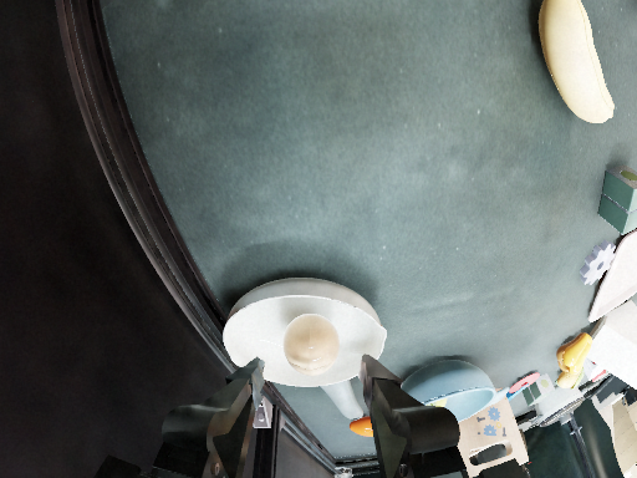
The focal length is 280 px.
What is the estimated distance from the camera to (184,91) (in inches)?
4.85

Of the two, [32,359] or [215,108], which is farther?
[215,108]

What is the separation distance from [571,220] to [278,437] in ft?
1.175

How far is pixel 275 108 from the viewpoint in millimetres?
132

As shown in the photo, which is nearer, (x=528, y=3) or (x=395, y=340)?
(x=528, y=3)

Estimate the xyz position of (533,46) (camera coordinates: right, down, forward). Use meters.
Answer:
(0.127, -0.113, 0.102)

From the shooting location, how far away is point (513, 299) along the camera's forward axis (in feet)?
0.706

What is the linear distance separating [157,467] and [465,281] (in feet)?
0.738

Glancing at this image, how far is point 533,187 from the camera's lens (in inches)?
6.05

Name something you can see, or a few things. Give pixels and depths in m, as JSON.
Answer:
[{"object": "green block", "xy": [605, 208], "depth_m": 0.150}, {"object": "toy gear", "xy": [596, 268], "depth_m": 0.188}, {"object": "banana", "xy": [566, 72], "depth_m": 0.088}]

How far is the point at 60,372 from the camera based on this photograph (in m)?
0.077

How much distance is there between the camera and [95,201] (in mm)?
125

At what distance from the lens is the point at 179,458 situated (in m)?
0.069

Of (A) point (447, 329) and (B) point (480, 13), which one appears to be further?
(A) point (447, 329)

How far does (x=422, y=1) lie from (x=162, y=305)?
0.246m

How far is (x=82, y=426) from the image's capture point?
7.7 cm

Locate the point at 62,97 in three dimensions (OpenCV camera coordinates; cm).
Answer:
(-14.4, -7.9, 9.6)

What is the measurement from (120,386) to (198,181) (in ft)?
0.419
